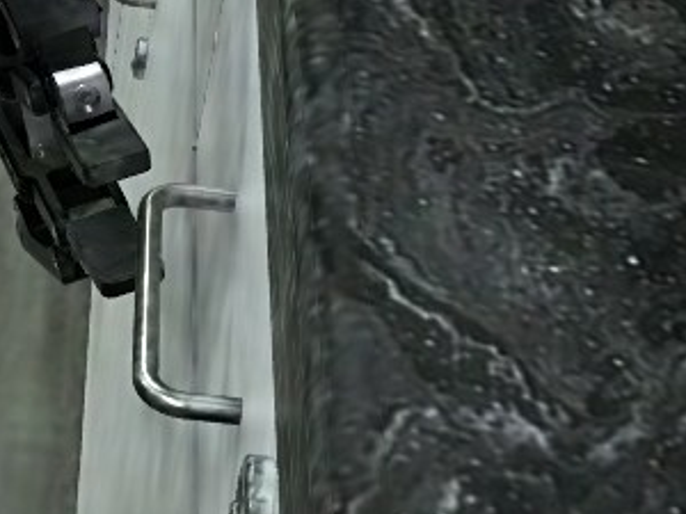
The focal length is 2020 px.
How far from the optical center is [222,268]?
2.141 feet

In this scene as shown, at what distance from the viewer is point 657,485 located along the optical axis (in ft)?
1.202

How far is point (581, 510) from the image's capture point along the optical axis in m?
0.357

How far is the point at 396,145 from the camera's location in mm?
440

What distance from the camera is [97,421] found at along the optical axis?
1286 millimetres

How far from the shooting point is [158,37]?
111.3cm

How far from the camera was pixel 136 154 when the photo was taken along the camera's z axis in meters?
0.609

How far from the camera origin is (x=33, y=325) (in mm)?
1738

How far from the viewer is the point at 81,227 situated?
0.657 m
